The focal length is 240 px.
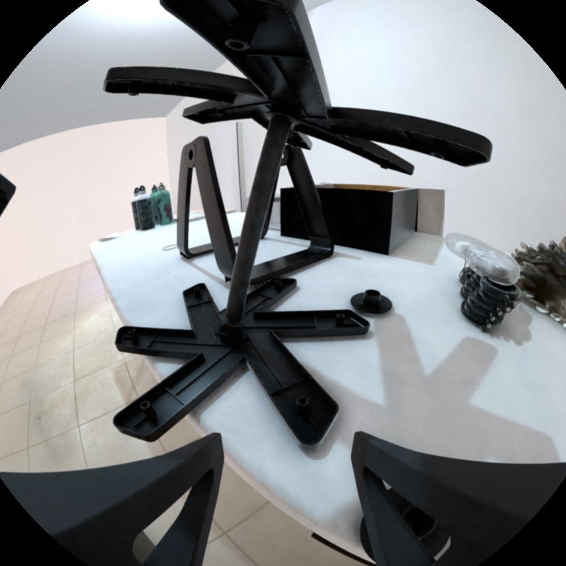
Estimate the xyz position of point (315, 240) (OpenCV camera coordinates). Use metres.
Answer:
(0.064, -0.084, 0.454)

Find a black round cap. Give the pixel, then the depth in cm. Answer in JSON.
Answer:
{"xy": [378, 301], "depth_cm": 25.2}

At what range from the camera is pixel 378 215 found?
41.3 centimetres

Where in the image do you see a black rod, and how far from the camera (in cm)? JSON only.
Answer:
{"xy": [278, 139], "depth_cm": 14.1}

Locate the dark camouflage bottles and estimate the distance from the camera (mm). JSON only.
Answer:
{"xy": [141, 201], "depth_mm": 869}

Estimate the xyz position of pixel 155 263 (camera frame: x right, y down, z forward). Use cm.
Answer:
(-27.5, -4.2, 45.7)

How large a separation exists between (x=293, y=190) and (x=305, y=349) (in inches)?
16.82

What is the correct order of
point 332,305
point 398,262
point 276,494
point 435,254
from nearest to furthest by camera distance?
1. point 276,494
2. point 332,305
3. point 398,262
4. point 435,254

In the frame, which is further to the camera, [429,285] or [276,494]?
[429,285]

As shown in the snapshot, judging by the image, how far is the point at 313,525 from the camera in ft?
0.255

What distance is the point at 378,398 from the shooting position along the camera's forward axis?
0.477 ft

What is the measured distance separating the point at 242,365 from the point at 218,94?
0.207 meters

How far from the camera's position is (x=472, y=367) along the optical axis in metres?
0.152

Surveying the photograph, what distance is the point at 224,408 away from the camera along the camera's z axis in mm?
146

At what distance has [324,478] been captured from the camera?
3.81 inches

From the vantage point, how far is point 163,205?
955 mm

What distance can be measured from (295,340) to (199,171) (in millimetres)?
275

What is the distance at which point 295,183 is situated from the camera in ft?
1.485

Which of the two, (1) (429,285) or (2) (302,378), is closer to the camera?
(2) (302,378)

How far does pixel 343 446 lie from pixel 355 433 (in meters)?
0.061
